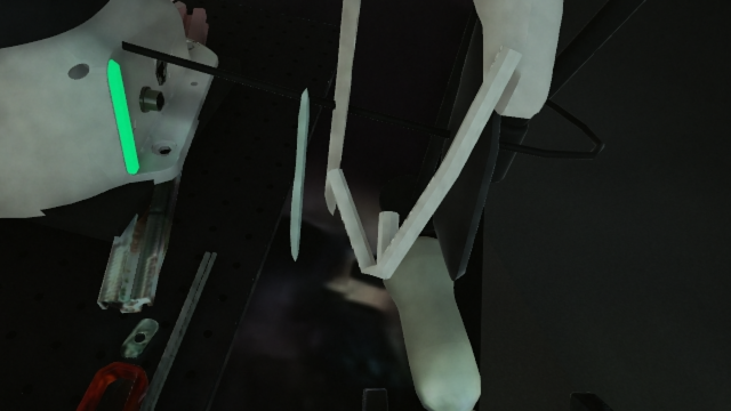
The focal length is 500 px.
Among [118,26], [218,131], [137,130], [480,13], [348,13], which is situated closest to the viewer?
[480,13]

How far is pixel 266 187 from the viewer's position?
1.210 ft

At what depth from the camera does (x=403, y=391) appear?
0.300m

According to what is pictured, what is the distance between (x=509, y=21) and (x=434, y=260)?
0.518 ft

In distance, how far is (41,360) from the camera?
0.262 meters

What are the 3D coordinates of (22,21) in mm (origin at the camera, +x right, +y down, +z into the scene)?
(-161, -86, 232)

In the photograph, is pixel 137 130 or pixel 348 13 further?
pixel 137 130

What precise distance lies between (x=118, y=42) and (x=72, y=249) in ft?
0.427

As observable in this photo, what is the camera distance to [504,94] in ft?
0.680

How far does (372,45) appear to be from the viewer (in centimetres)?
55.9

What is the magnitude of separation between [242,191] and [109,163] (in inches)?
3.56

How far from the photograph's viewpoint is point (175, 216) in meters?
0.339

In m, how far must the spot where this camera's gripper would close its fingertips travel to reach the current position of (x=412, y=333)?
0.134

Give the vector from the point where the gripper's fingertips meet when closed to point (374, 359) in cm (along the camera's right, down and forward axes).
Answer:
(-2.9, 2.9, 15.2)

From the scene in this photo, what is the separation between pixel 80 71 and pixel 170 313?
144 millimetres

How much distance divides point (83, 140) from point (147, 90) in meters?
0.057

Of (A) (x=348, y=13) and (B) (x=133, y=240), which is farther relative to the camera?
(B) (x=133, y=240)

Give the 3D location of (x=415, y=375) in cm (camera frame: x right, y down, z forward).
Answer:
(2.8, 9.7, 28.4)

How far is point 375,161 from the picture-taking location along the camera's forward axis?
432 mm

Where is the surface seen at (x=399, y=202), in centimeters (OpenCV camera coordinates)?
(2.6, -0.2, 38.5)

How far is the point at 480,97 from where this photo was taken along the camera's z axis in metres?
0.199

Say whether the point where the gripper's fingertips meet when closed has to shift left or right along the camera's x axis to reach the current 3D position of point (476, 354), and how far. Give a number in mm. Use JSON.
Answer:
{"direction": "right", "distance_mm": 38}

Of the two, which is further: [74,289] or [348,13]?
[74,289]

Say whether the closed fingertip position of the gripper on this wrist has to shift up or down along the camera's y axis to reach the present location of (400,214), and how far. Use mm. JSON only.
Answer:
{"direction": "up", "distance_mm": 60}

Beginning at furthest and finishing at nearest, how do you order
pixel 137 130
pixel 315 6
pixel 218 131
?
pixel 315 6 > pixel 218 131 > pixel 137 130

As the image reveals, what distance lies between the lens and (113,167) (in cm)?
30.9

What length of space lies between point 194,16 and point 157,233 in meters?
0.269
